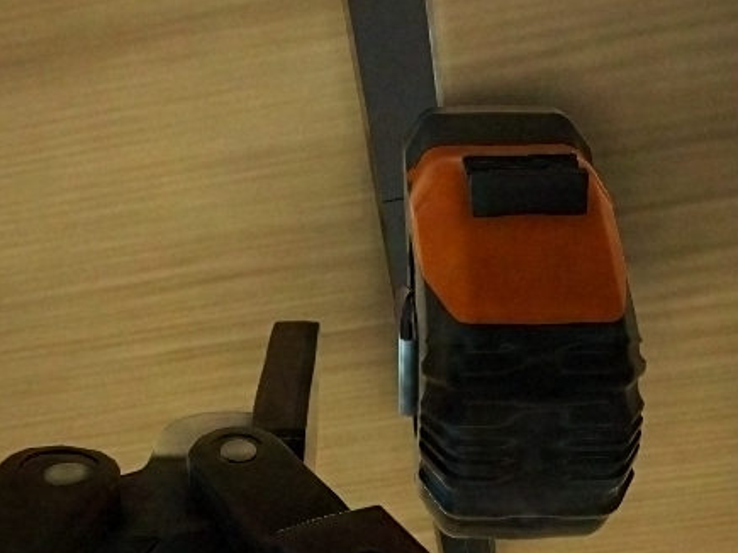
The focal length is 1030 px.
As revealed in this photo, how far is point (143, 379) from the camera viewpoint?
23.0cm

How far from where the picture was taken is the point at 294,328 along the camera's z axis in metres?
0.153

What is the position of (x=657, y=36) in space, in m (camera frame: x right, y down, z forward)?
(0.056, -0.047, 0.205)

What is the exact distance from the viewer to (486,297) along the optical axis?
0.513 ft

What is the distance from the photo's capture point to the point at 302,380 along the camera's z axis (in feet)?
0.453

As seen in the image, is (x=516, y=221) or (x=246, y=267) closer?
(x=516, y=221)

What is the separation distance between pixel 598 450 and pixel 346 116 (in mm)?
88

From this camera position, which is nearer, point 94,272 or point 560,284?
point 560,284

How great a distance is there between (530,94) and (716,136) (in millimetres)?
39

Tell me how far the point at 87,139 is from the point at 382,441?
9.3 centimetres

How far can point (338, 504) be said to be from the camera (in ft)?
0.349

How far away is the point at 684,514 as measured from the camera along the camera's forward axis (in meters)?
0.245

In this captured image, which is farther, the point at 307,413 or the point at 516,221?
the point at 516,221

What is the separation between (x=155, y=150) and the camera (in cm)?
21.2

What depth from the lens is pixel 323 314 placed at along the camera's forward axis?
22.5cm

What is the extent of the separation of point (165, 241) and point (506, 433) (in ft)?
0.309

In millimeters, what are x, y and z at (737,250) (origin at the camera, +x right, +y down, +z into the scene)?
(78, -5, 221)
